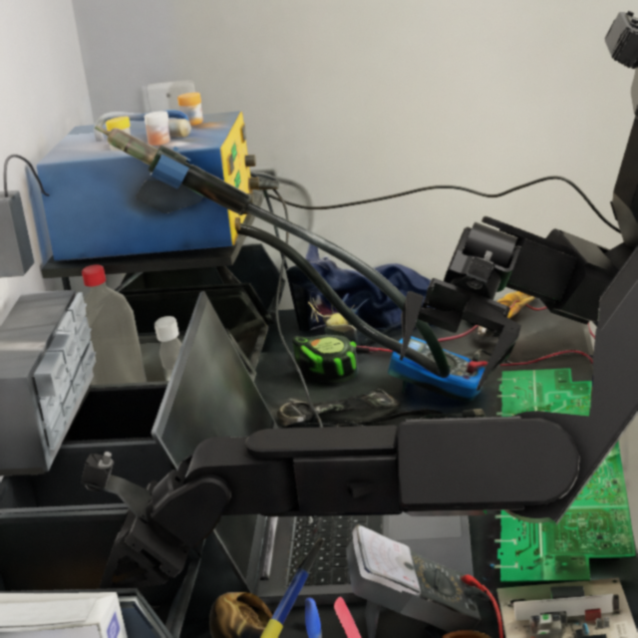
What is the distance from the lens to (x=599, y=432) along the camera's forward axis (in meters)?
1.237

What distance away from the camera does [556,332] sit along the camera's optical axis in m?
2.004

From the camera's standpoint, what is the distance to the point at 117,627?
1288 millimetres

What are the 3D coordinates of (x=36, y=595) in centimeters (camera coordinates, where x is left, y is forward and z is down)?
(27.4, 129.4, 26.8)

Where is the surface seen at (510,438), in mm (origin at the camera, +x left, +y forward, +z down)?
(-177, 1230, 110)

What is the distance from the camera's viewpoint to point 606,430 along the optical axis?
123.7 centimetres

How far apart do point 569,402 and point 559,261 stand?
18.6 cm

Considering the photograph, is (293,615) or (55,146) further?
(55,146)

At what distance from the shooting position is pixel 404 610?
1350 mm

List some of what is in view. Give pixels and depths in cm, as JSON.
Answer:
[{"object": "grey multimeter", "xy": [378, 564], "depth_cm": 134.2}]

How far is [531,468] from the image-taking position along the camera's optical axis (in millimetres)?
1222

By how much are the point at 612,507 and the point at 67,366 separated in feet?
2.116

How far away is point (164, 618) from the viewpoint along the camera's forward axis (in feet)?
4.796

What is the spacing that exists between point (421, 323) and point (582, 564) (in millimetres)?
406

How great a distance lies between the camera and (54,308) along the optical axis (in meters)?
1.622

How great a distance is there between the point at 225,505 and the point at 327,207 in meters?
0.779

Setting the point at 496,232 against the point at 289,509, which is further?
the point at 496,232

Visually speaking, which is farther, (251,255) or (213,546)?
(251,255)
